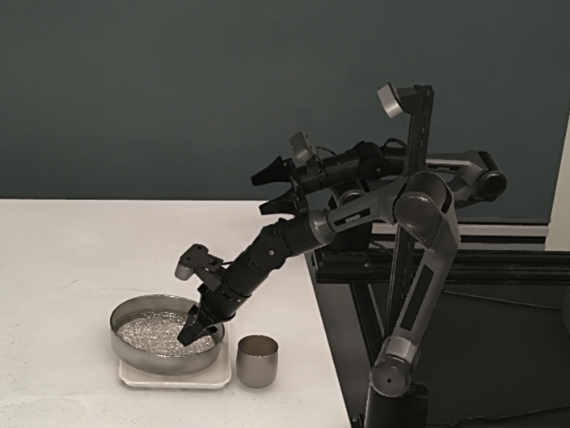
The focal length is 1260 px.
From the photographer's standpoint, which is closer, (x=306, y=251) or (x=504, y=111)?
(x=306, y=251)

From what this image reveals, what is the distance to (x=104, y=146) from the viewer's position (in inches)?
113.16

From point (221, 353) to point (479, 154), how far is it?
0.698m

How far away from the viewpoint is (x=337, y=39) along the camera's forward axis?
2808 mm

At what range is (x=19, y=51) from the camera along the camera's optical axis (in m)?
2.755

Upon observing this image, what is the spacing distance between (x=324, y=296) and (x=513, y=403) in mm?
956

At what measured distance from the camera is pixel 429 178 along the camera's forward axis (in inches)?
73.22

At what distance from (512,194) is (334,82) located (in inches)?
20.77

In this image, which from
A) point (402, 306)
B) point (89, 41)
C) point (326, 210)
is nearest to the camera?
point (326, 210)

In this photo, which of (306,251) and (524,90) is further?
(524,90)

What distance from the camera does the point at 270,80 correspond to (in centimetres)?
283.8

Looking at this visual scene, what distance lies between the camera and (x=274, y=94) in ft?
9.363

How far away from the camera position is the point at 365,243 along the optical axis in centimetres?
254.2

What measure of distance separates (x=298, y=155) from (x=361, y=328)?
359mm

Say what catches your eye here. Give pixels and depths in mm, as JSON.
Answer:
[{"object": "silver metal sieve", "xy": [126, 349], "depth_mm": 2166}, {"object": "metal cup", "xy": [263, 357], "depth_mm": 2132}]

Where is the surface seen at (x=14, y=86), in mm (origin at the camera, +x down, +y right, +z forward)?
(-281, -599, 2791)

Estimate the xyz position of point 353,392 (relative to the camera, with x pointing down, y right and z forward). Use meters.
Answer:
(0.461, 0.177, 3.249)

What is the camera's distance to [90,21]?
2.739 metres
